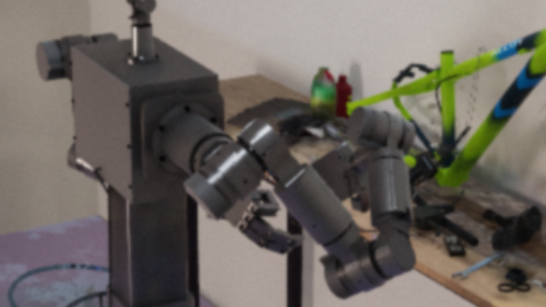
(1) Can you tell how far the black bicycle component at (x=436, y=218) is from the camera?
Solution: 3.23 m
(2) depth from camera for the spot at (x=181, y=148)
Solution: 2.39 m
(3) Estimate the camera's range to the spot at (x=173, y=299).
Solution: 2.74 m
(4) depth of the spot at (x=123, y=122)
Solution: 2.51 m
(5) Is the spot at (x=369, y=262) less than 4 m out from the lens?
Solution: yep
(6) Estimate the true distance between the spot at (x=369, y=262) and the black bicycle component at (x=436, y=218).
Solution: 0.90 m
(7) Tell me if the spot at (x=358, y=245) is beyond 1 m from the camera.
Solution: yep
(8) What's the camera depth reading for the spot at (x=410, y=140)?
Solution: 2.50 m
